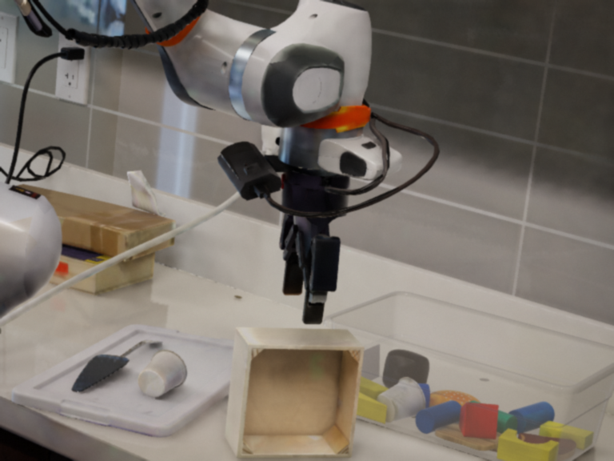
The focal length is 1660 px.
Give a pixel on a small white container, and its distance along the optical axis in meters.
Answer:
(165, 370), 1.943 meters

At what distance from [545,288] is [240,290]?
20.22 inches

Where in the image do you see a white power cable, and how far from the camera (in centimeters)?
(100,266), 219.1 centimeters

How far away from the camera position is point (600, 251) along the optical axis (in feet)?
6.92

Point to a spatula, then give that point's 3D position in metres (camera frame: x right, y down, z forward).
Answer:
(95, 371), at (-0.253, 0.169, 1.990)

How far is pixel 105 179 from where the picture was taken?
2.63 m

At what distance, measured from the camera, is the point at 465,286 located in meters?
2.22

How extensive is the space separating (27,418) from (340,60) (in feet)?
1.86

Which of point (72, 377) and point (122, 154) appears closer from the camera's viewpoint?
point (72, 377)

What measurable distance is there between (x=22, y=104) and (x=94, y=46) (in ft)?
3.81

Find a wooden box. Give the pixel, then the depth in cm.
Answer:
[316,404], 189.6 cm

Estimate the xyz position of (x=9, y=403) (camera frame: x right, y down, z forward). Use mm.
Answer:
(-343, 200, 1919)

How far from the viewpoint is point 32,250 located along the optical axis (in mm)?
1433

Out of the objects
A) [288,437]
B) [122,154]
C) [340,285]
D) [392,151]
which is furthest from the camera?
[122,154]

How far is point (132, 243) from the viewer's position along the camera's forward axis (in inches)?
94.04

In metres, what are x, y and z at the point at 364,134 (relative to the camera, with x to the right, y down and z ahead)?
(0.061, -0.102, 1.777)

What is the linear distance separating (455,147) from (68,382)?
61.8 centimetres

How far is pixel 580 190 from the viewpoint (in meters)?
2.12

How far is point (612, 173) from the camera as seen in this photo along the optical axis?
6.843 ft

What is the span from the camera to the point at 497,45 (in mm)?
2169

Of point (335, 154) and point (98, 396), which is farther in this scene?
point (98, 396)
